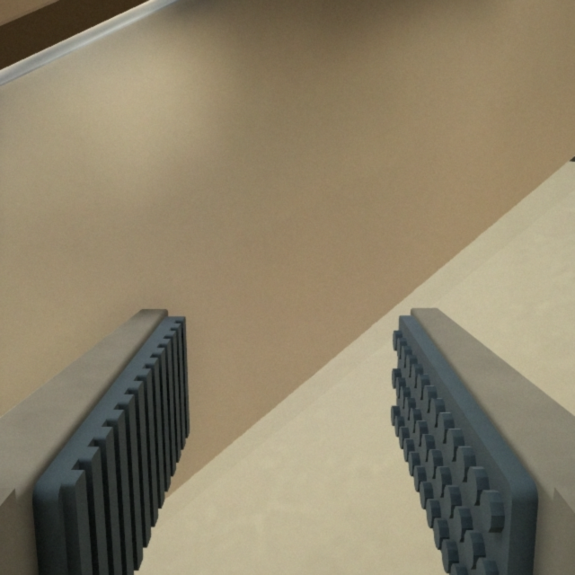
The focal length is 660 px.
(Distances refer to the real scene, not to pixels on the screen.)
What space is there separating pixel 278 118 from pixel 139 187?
2.7 centimetres

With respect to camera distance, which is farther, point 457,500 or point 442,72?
point 442,72

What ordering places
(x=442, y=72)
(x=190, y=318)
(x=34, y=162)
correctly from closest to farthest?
1. (x=34, y=162)
2. (x=190, y=318)
3. (x=442, y=72)

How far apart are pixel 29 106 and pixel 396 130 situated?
69 mm

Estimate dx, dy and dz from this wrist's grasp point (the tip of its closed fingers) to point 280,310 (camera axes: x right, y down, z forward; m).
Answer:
(-0.002, -0.009, 0.018)

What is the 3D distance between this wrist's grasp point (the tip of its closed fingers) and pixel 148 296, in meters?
0.025

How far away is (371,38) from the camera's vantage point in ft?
0.391

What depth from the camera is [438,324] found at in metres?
0.093

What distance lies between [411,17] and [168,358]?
8.0cm

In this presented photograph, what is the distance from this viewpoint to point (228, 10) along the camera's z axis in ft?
0.332

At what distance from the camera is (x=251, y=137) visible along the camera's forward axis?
109mm

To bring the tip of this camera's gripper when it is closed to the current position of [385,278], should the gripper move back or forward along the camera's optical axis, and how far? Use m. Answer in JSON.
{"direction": "forward", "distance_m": 0.033}

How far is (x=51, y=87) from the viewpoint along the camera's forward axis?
8.9 centimetres

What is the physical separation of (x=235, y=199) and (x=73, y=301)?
0.102 feet

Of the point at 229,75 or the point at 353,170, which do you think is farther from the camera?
the point at 353,170

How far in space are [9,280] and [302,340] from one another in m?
0.055

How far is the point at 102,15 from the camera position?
1.515ft

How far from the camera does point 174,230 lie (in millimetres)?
105

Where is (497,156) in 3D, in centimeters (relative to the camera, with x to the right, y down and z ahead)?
(4.7, -2.9, 14.8)

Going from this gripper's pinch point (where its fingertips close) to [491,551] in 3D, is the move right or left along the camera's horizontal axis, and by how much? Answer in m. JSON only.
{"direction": "right", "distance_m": 0.016}

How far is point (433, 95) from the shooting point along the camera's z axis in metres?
0.132

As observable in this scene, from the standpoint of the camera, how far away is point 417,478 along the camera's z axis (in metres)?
0.082

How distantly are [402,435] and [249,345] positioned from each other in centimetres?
3.6

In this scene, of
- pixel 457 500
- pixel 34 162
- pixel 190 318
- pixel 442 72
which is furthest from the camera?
pixel 442 72

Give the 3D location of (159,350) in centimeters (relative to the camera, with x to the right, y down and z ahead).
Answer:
(-1.6, 0.8, 8.4)

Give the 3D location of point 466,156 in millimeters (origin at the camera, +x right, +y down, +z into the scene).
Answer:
(38, -28, 142)

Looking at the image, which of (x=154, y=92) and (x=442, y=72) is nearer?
(x=154, y=92)
